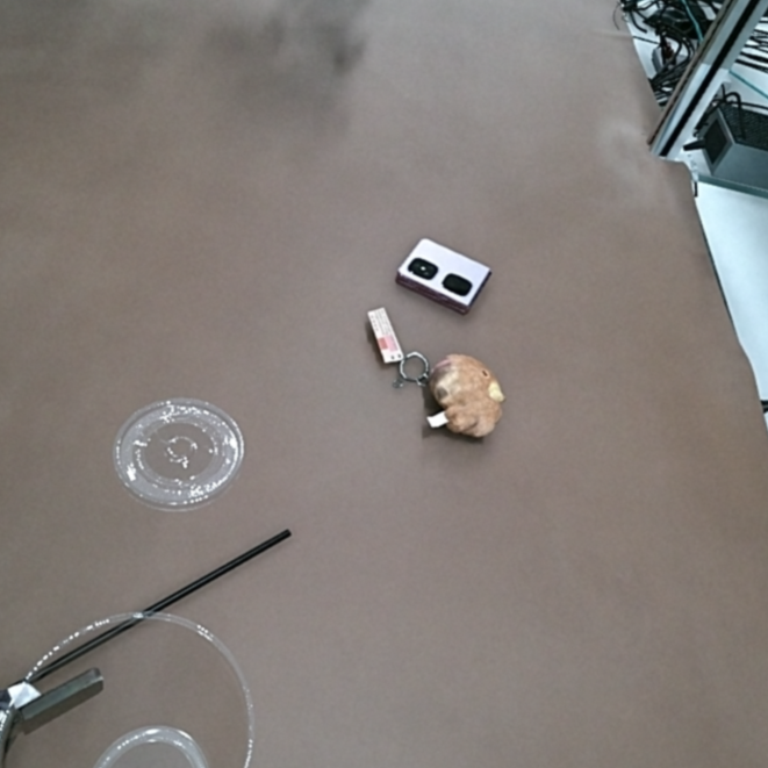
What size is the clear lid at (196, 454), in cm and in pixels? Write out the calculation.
Physical size ≈ 10.0 cm
Opposite edges: (112, 454), (243, 454)
Apparent size = 243 − 112 = 131 px
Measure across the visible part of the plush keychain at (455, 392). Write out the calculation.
Physical size ≈ 6.3 cm
Opposite edges: (430, 387), (499, 403)
Apparent size = √((499 − 430)² + (403 − 387)²) = 71 px
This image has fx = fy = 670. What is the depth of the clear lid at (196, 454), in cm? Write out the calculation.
Distance from the camera = focal length × physical size / apparent size = 670 × 10.0 / 131 = 51.1 cm
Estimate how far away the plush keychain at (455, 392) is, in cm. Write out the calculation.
Distance from the camera = focal length × physical size / apparent size = 670 × 6.3 / 71 = 59.5 cm
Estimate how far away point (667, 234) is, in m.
0.87
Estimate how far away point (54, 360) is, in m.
0.58
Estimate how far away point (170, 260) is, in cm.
68.1
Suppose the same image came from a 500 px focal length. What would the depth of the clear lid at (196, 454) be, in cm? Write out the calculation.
Distance from the camera = focal length × physical size / apparent size = 500 × 10.0 / 131 = 38.2 cm
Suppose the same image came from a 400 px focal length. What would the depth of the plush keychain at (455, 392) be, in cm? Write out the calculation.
Distance from the camera = focal length × physical size / apparent size = 400 × 6.3 / 71 = 35.5 cm
